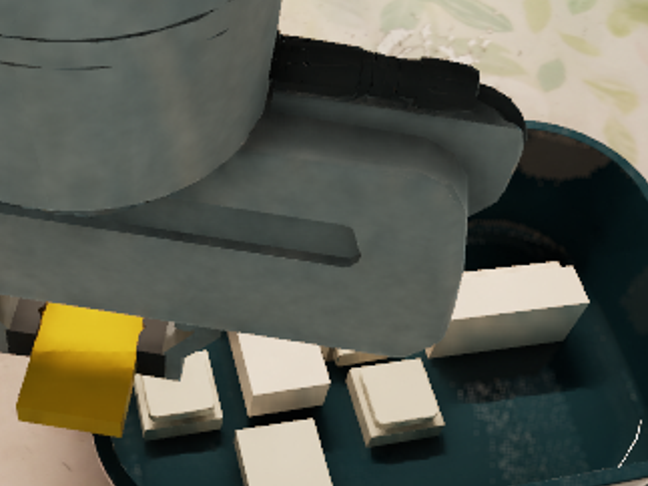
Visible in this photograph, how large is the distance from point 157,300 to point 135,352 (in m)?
0.047

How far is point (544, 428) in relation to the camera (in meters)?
0.443

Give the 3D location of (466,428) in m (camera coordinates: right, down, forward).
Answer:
(0.059, 0.077, 0.437)

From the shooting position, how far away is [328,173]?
0.232 metres

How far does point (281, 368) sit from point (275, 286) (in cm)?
15.3

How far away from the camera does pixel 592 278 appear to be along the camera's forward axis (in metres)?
0.482

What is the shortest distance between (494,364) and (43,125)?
0.307 metres

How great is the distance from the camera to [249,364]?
411 millimetres

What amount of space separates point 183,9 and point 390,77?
6.2 centimetres

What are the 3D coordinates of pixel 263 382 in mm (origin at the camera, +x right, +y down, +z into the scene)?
(-24, 55, 407)

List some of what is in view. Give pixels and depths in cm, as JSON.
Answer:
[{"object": "yellow toy brick", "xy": [87, 364], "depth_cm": 31.0}, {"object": "white square toy brick", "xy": [404, 414], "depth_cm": 41.9}]

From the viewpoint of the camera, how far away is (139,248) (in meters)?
0.257

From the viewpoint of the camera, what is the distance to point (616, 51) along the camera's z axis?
0.597m

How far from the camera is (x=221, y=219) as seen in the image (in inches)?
9.84

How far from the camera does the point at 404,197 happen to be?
0.235 metres
